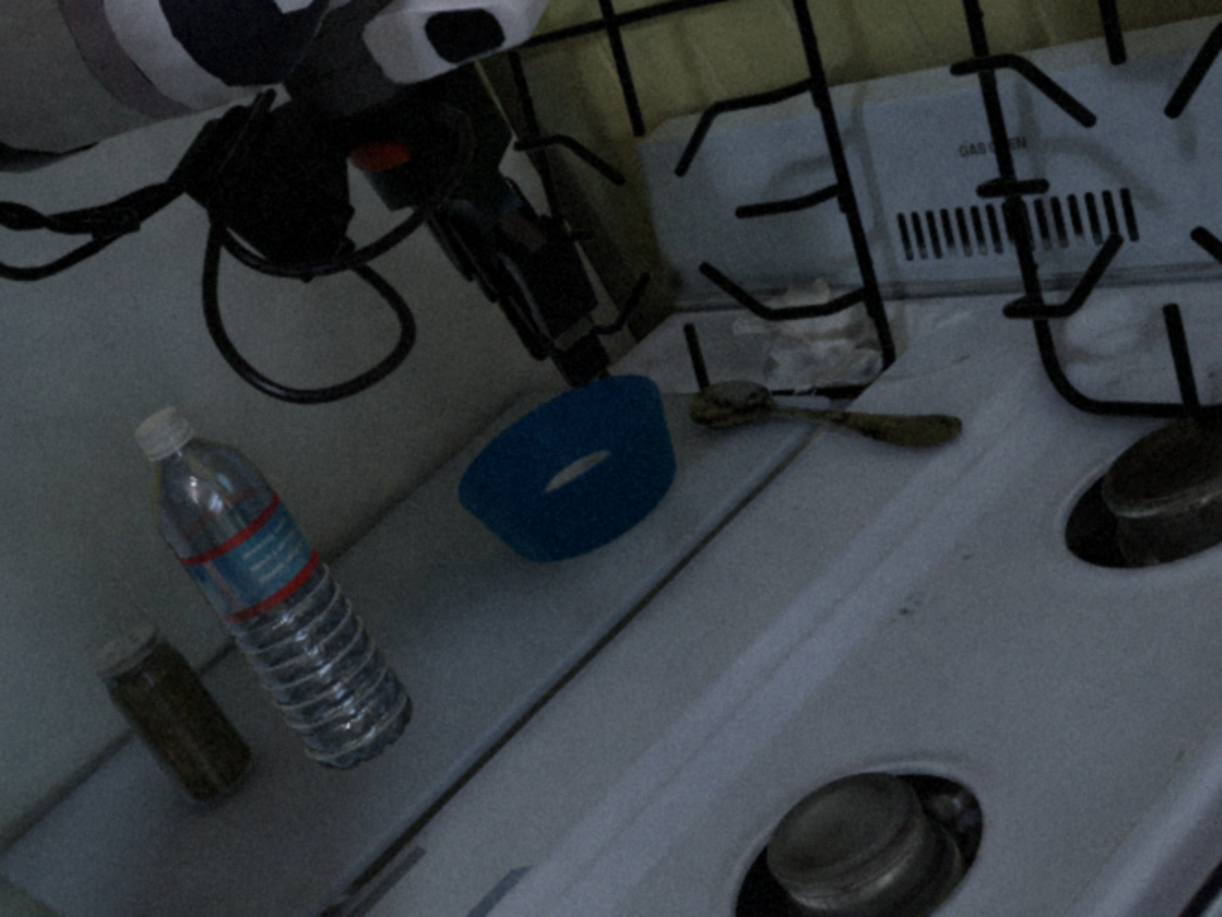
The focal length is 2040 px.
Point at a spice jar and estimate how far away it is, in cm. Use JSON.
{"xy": [220, 762], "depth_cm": 102.8}
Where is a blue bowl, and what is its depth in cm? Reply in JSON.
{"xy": [551, 531], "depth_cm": 103.3}
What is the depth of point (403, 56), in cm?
83.5
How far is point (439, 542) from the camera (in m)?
1.166
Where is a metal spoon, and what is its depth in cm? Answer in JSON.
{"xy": [716, 413], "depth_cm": 110.6}
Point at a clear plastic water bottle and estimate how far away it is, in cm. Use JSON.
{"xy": [244, 557], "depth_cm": 93.5}
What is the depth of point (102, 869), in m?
1.033
